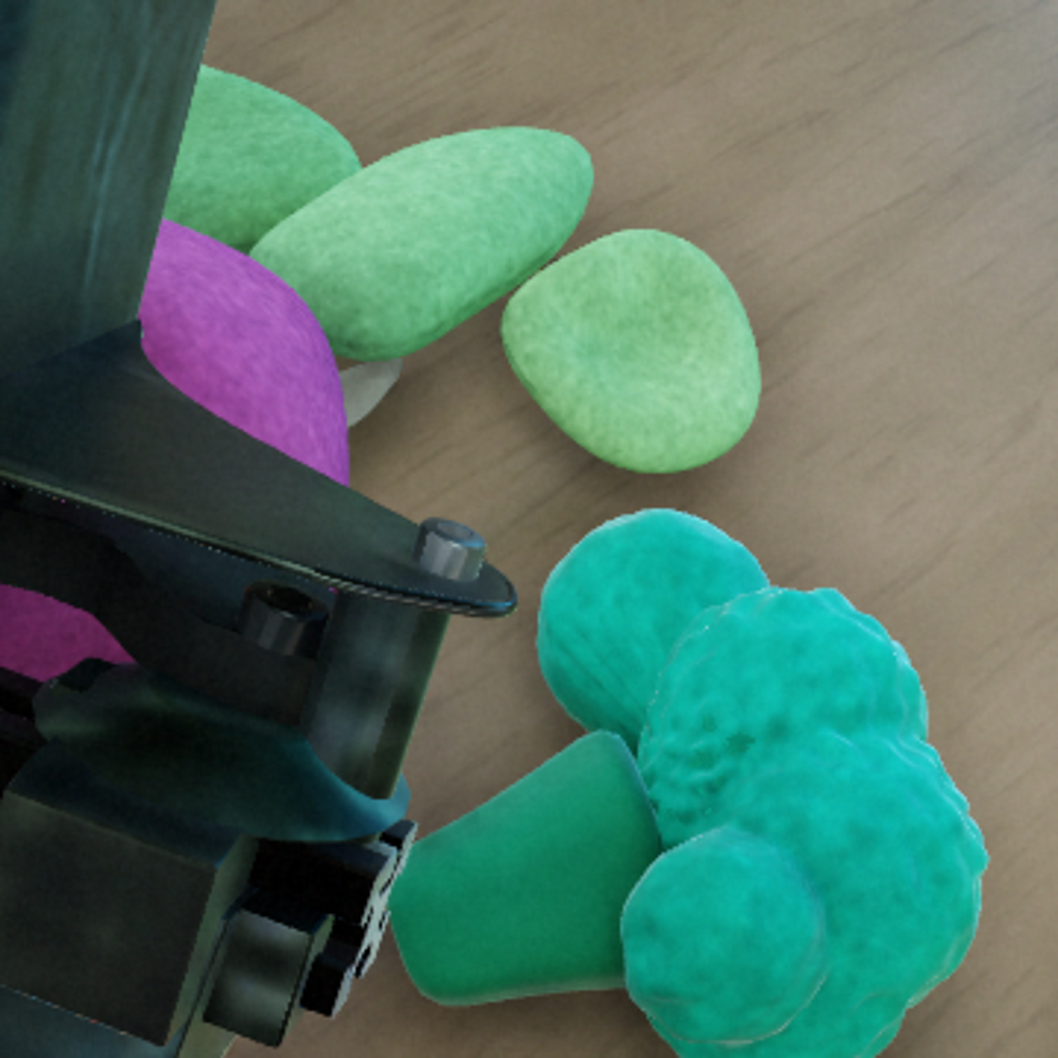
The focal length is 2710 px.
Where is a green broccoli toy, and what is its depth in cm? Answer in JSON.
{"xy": [765, 841], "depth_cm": 22.6}
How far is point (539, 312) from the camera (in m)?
0.275
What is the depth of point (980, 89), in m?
0.341
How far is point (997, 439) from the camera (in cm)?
30.3
